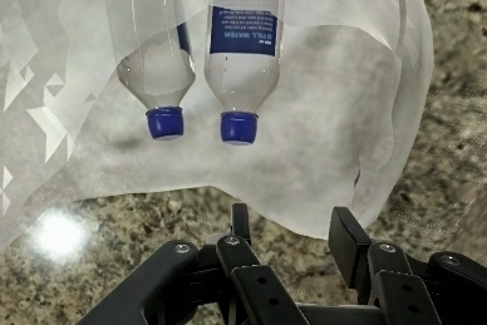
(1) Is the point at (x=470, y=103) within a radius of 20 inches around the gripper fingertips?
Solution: yes
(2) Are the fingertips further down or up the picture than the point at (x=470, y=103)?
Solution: down
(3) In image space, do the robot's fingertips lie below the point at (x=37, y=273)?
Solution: no
